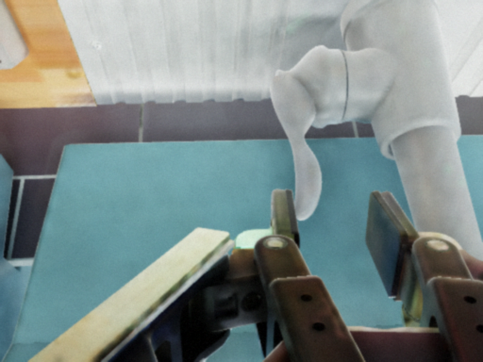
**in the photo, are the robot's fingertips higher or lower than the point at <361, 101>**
Lower.

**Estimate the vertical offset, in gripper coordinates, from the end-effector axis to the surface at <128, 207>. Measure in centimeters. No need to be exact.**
Down: 2 centimeters.

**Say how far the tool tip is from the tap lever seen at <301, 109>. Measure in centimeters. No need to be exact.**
5 centimeters.

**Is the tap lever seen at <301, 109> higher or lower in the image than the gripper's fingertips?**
Higher.

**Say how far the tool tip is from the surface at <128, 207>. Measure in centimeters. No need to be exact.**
10 centimeters.

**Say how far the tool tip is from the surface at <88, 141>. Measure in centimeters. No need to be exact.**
16 centimeters.

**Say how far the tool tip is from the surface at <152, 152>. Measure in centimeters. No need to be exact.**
10 centimeters.

